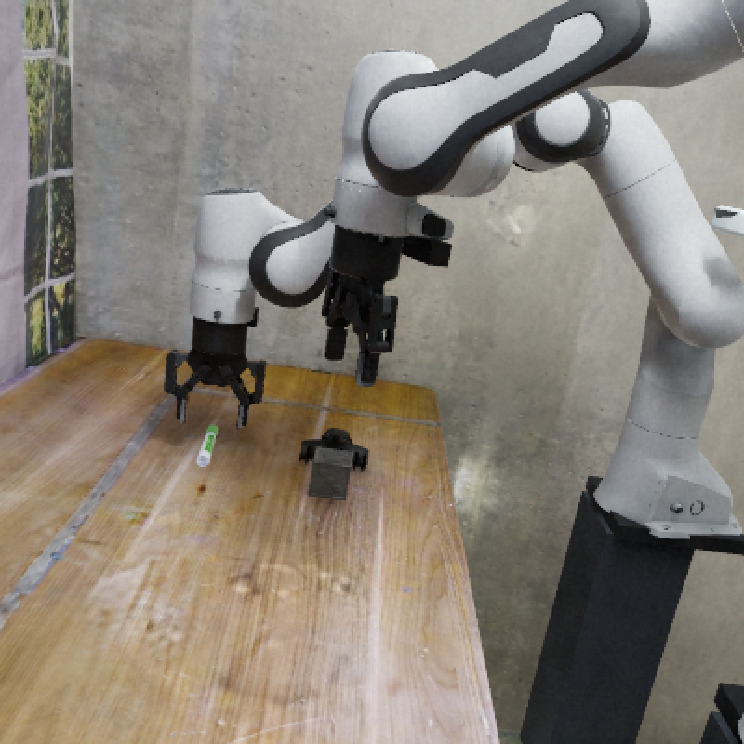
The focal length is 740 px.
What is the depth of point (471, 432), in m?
1.658
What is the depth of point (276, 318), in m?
1.565
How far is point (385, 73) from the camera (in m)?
0.719
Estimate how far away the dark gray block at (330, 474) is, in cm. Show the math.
Physical size ≈ 7.5 cm
Endpoints: (327, 498), (334, 448)
Size in pixels = √((334 − 327)² + (498 − 448)²) = 50 px
Depth = focal length × physical size ÷ size in pixels = 740 × 7.5 ÷ 50 = 111.0 cm
